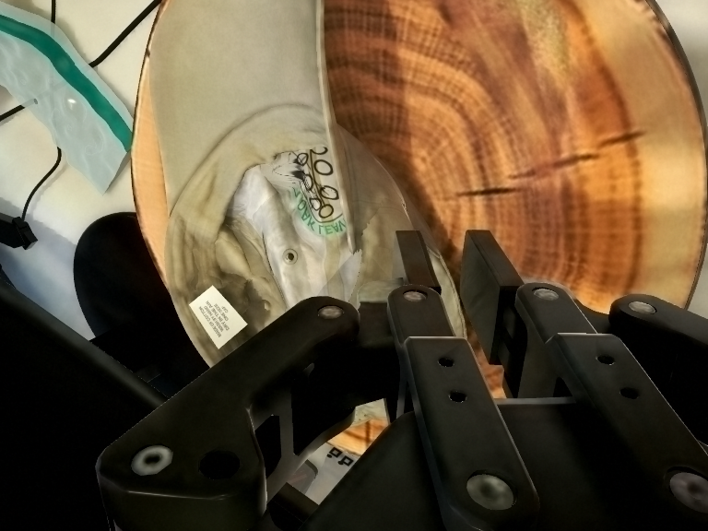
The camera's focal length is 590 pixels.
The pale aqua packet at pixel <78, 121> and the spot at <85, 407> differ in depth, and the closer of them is the spot at <85, 407>.
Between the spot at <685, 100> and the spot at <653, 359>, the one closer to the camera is the spot at <653, 359>.
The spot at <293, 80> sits 287 mm from the camera.
